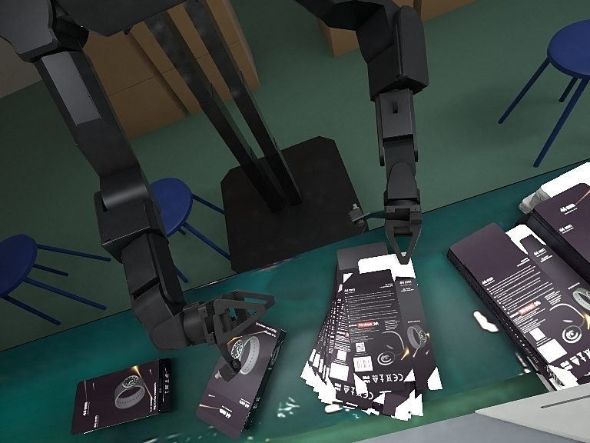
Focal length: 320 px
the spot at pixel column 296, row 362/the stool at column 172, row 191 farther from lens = stool at column 172, row 191
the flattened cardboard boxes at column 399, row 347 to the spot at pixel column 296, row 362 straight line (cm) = 20.6
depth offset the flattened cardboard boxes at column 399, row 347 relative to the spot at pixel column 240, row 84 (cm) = -31.7
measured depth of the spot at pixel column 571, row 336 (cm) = 49.6
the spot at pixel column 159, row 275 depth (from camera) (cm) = 56.3
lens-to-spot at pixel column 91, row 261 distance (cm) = 193.7
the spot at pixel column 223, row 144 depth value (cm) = 209.9
